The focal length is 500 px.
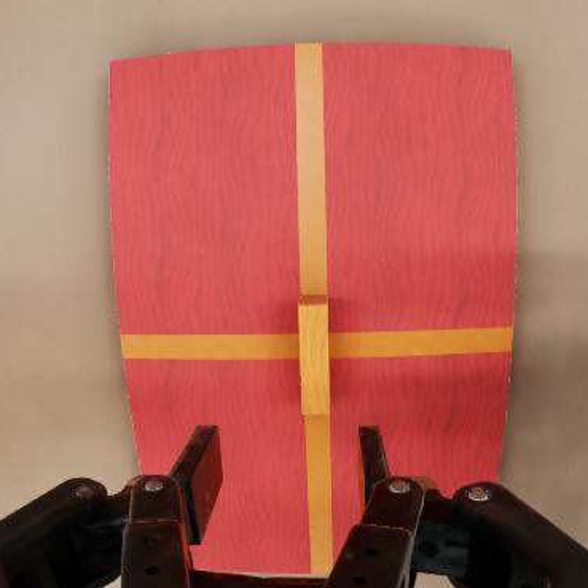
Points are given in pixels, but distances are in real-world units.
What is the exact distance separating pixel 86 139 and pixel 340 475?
0.251 metres

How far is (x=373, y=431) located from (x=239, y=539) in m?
0.195

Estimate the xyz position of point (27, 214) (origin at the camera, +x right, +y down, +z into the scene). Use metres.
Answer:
(-0.170, -0.049, 0.282)

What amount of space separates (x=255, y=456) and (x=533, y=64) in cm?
28.4

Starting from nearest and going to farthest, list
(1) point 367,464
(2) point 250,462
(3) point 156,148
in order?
(1) point 367,464 → (3) point 156,148 → (2) point 250,462

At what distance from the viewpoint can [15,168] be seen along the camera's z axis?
0.909 feet

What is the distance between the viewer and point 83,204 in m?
0.279

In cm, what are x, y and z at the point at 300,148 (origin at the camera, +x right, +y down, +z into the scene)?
(0.3, -7.4, 24.6)

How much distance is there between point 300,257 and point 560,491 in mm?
246

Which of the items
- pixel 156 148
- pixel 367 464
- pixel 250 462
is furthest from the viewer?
pixel 250 462

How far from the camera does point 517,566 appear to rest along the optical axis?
8.2cm

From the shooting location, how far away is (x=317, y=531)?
0.942ft

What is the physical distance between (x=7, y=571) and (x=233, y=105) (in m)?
0.227

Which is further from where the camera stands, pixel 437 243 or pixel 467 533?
pixel 437 243

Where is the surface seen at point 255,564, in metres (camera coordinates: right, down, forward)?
(-0.027, 0.179, 0.295)

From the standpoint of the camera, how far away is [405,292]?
25.6 centimetres

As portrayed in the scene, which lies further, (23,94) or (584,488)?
(584,488)

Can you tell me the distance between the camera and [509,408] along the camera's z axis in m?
0.286

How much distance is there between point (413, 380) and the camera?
0.265 meters

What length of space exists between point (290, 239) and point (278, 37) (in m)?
0.117

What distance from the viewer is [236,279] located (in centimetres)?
26.0

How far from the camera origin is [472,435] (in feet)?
0.883
